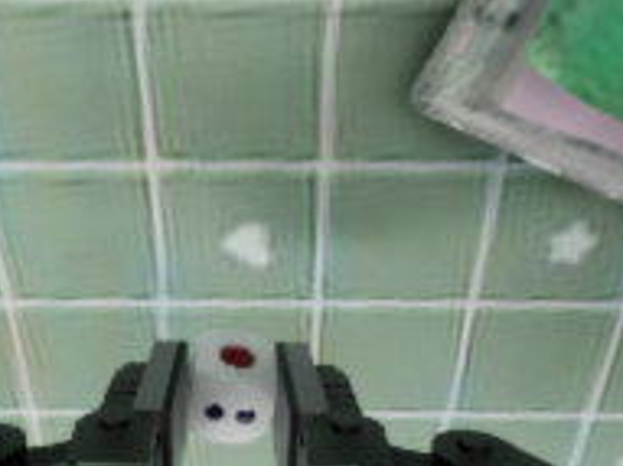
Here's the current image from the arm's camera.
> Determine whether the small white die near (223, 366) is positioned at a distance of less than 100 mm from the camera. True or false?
False.
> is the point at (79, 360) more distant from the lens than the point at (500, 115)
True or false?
True.
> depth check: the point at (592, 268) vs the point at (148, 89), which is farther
The point at (592, 268).
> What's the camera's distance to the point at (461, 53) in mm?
188 mm.
